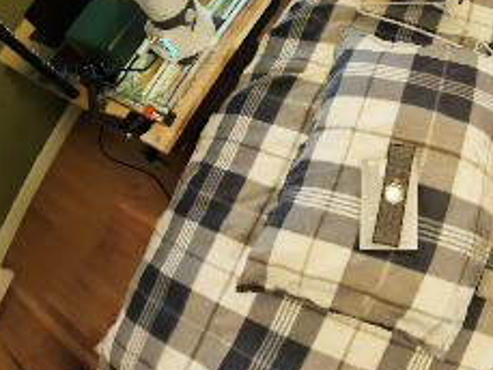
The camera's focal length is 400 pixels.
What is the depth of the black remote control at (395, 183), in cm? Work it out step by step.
Real size ~ 18.5 cm
Edges: (385, 244), (402, 144)
Size in pixels = sqrt((402 - 385)**2 + (244 - 144)**2) = 101 px
Distance = focal length * real size / size in pixels = 400 * 18.5 / 101 = 73.3 cm
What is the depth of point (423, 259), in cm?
69.6
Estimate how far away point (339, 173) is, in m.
0.77
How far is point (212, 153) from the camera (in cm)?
102.8
